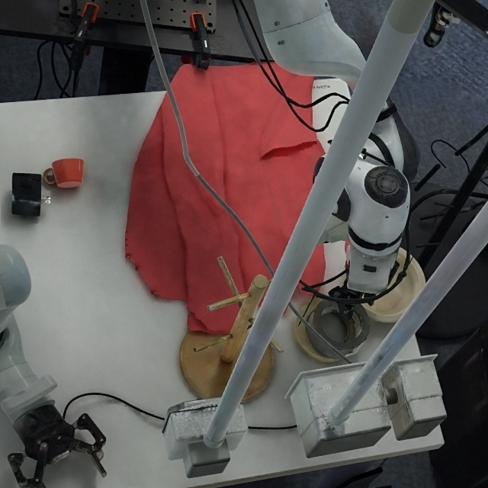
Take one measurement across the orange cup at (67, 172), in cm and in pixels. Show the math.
True size ≈ 7.5 cm
Edges: (43, 172), (83, 172)
Apparent size = 83 - 43 = 40 px
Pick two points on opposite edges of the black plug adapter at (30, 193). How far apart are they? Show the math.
True size ≈ 7.3 cm
Edges: (30, 215), (31, 173)
Apparent size = √((31 - 30)² + (215 - 173)²) = 42 px
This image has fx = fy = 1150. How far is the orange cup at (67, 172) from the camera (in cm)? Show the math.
Distance from the camera = focal length · true size / apparent size = 1150 · 7.5 / 40 = 215.6 cm
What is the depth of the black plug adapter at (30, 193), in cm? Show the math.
Distance from the camera = focal length · true size / apparent size = 1150 · 7.3 / 42 = 199.9 cm
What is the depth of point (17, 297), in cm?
158.8
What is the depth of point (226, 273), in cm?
179.5
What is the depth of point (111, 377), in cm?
194.1
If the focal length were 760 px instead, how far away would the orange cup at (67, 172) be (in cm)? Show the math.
Distance from the camera = focal length · true size / apparent size = 760 · 7.5 / 40 = 142.5 cm
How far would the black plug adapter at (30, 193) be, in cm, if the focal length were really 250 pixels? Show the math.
Distance from the camera = focal length · true size / apparent size = 250 · 7.3 / 42 = 43.5 cm
